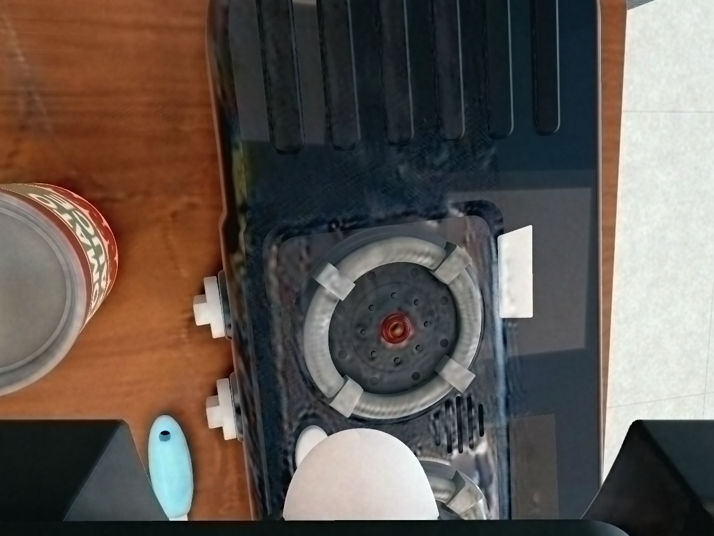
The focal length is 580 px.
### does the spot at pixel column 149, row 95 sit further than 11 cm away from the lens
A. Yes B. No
A

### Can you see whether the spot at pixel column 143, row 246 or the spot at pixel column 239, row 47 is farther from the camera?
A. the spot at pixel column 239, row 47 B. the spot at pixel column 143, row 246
B

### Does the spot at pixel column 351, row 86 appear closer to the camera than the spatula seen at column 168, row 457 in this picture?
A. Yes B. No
A

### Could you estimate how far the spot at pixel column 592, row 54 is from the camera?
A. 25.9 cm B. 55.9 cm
A

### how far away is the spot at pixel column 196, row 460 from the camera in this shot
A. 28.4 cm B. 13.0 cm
A

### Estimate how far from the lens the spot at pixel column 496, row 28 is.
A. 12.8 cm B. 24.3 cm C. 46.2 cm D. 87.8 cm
B

